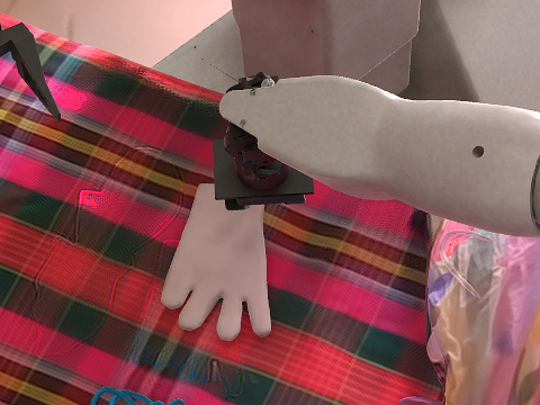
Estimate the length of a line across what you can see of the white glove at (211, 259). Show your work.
Real size ≈ 10.2 cm
Edges: (176, 250), (266, 274)
Size in the image = √((266 − 176)² + (274 − 250)²) = 93 px
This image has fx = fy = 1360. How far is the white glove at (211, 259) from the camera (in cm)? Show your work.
Depth = focal length × real size ÷ size in the image = 1360 × 10.2 ÷ 93 = 149.2 cm
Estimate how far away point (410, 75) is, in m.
1.827
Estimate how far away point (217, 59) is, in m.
1.983
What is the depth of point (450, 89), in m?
1.782
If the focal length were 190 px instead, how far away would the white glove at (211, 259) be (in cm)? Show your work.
Depth = focal length × real size ÷ size in the image = 190 × 10.2 ÷ 93 = 20.8 cm
